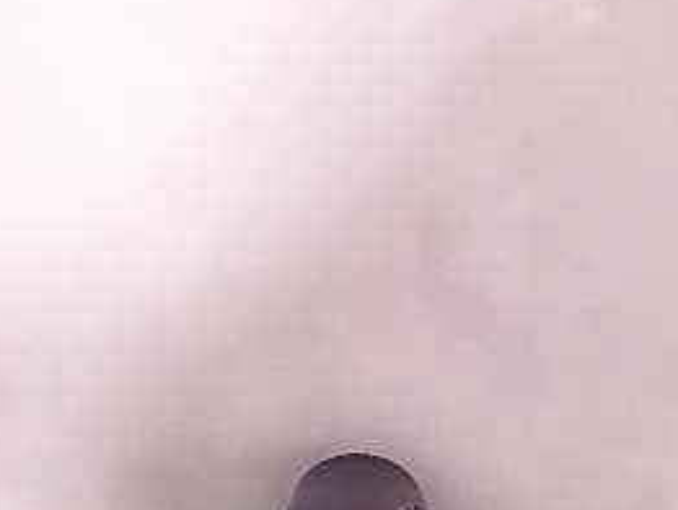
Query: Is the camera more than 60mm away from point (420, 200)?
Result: Yes
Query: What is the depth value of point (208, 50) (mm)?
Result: 104mm
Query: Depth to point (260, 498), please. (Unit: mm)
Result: 118mm
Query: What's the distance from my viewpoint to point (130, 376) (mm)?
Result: 113mm
